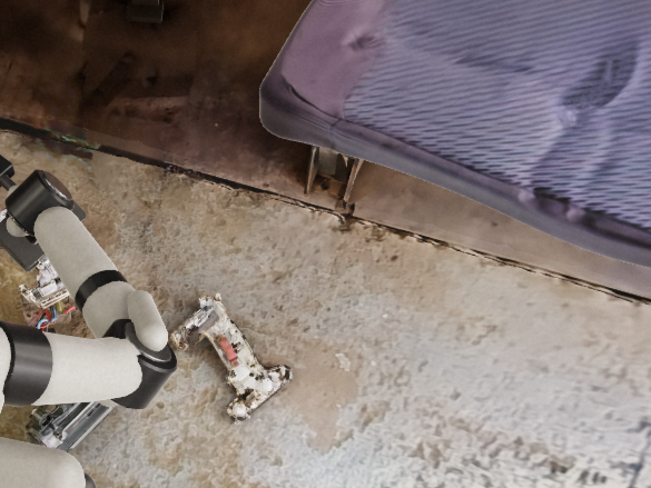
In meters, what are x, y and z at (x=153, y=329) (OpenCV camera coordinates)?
(-0.191, 0.095, 3.689)

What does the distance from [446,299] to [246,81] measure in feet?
1.332

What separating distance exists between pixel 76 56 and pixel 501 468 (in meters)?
0.803

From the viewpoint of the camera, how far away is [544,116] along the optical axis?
4.083 metres

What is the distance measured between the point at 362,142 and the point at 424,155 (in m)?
0.082

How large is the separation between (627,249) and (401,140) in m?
0.303

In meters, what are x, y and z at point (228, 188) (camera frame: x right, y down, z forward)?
(-0.127, -0.073, 4.359)

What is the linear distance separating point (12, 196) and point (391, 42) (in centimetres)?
53.9

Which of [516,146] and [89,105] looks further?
[89,105]

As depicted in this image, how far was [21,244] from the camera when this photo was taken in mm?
4050

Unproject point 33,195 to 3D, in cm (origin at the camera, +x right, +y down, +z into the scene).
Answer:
(-33.9, -5.7, 387.2)

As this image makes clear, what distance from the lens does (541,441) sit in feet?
13.774

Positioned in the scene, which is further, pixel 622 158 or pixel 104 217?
pixel 104 217

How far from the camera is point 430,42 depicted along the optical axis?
162.53 inches

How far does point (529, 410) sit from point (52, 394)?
2.842 ft

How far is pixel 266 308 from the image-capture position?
4273mm

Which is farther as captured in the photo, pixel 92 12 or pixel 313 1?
pixel 92 12

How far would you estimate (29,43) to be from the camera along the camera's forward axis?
442.9cm

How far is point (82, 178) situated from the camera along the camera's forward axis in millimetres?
4351

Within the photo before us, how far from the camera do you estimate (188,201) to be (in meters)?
4.339

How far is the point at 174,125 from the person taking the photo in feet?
14.384
